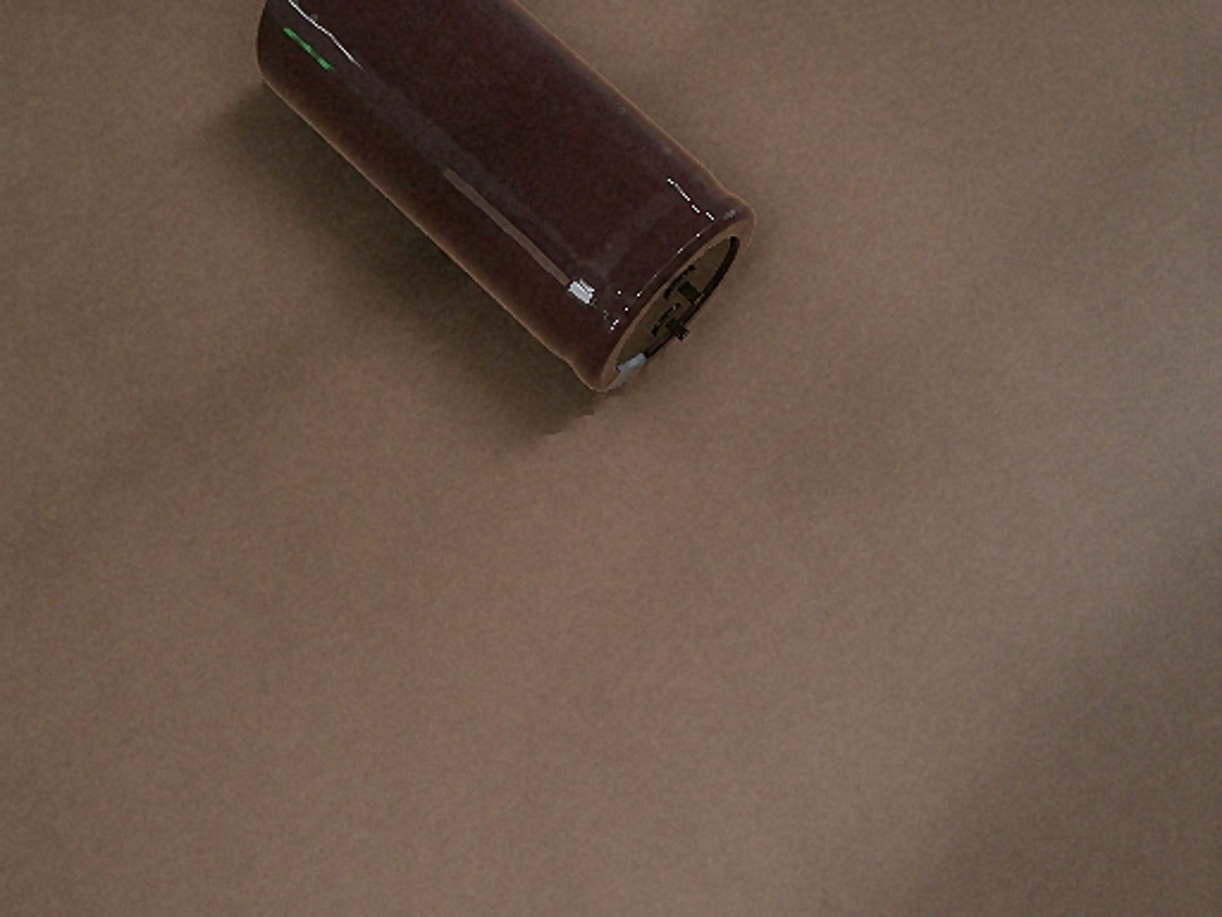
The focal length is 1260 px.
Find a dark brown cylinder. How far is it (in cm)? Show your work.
Position in the image: (411, 118)
Opposite edges: (420, 228), (579, 56)
Apparent size = √((579 - 420)² + (228 - 56)²) = 234 px
Physical size ≈ 2.9 cm
Distance = focal length × physical size / apparent size = 1260 × 2.9 / 234 = 15.6 cm
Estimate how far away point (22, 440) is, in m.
0.153
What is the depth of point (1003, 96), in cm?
19.5
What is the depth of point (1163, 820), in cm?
15.6
